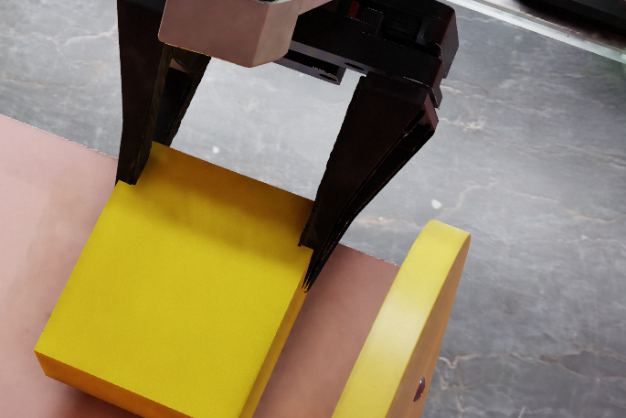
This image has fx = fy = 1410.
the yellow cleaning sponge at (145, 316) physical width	7.3 centimetres
